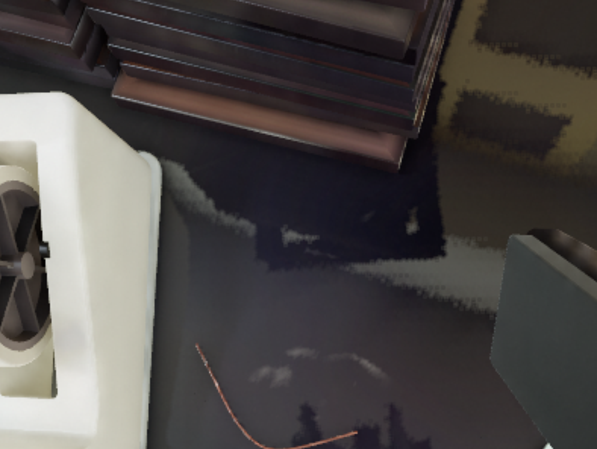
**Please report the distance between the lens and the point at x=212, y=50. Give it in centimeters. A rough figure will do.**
Somewhere near 36 cm.

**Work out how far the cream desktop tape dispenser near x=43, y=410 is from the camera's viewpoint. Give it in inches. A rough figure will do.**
About 12 in.

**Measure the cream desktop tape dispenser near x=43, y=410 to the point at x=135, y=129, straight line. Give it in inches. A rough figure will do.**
It's about 7 in.

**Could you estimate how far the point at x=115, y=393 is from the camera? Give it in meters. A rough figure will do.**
Roughly 0.33 m.

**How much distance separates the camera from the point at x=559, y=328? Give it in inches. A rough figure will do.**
I'd say 3 in.

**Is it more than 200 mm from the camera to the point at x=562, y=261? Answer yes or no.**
no

